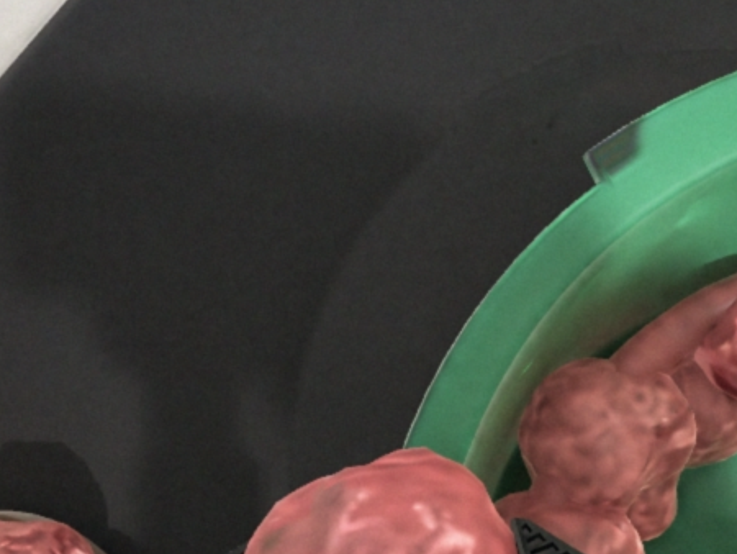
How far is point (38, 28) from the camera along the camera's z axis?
0.48m

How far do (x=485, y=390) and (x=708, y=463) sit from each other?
0.586 ft

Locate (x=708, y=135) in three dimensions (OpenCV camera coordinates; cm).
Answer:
(12.3, -5.1, 24.8)

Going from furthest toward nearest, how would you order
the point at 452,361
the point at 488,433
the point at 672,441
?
the point at 672,441
the point at 488,433
the point at 452,361

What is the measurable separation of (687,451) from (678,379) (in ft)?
0.14

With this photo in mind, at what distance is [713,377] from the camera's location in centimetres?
31.1

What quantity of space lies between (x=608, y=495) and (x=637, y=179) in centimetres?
12.6

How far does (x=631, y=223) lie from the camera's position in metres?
0.24

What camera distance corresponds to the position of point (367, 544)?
0.460 ft

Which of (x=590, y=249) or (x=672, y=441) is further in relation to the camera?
(x=672, y=441)

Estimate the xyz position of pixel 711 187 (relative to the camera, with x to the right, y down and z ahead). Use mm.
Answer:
(129, -34, 257)

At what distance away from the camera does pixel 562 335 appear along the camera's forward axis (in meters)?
0.29

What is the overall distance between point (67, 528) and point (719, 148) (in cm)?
32.3

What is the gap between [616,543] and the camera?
268mm

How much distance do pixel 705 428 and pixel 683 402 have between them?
0.125 ft

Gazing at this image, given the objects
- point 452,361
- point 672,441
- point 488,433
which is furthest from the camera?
point 672,441

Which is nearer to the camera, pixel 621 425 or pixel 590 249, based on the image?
pixel 590 249

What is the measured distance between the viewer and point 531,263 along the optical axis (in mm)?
244

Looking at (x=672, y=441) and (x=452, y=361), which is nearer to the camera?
(x=452, y=361)

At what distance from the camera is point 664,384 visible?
0.950 feet

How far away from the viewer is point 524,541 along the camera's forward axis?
0.16 m

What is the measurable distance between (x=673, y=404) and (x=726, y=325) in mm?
45

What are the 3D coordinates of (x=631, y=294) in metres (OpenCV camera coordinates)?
(0.122, 0.008, 0.317)
